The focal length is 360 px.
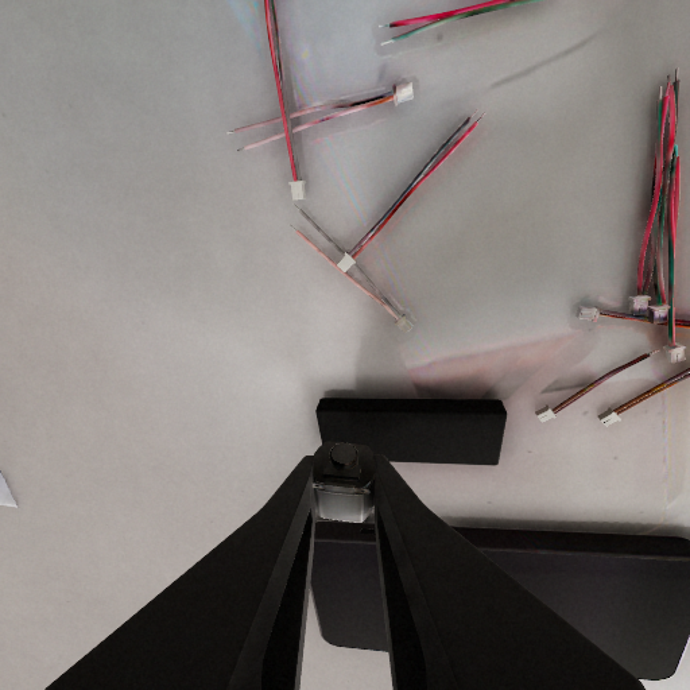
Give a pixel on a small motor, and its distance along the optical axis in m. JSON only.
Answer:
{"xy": [352, 487], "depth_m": 0.098}

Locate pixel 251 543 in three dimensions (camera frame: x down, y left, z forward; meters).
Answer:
(0.034, 0.016, 0.062)

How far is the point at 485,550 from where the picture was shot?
0.146 metres

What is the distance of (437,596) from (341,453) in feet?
0.179

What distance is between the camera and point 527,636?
42mm

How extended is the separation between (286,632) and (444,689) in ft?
0.169

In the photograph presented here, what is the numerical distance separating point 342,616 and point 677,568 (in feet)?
0.467

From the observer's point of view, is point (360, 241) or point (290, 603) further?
point (360, 241)

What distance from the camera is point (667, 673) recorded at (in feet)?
0.520

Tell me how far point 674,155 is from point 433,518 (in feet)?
0.364

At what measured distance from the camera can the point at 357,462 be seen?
10.3 cm

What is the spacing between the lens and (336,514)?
10.6 centimetres

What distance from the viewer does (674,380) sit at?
0.385 ft

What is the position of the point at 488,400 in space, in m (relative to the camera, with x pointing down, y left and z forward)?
(0.020, -0.052, 0.129)

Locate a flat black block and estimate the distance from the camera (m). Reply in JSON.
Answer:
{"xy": [485, 419], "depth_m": 0.125}

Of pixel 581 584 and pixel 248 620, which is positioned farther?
pixel 581 584

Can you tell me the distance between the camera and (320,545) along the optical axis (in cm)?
16.0

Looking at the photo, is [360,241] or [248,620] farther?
[360,241]

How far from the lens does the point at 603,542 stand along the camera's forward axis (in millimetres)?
141
